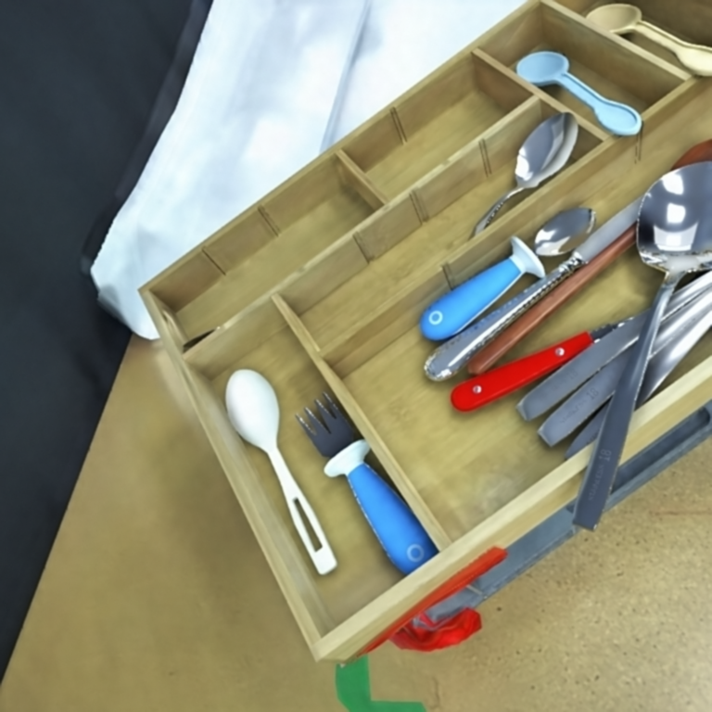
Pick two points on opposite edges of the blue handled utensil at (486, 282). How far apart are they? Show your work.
Actual size: about 13.1 cm
Endpoints: (420, 326), (595, 213)
Apparent size = sqrt((595 - 420)^2 + (326 - 213)^2) = 208 px
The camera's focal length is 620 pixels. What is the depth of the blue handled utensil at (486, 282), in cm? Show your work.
Depth = focal length * actual size / apparent size = 620 * 13.1 / 208 = 39.0 cm
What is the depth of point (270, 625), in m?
0.480
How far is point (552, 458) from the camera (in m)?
0.346
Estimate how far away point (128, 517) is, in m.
0.569
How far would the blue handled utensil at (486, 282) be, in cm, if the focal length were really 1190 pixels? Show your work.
Depth = focal length * actual size / apparent size = 1190 * 13.1 / 208 = 74.9 cm
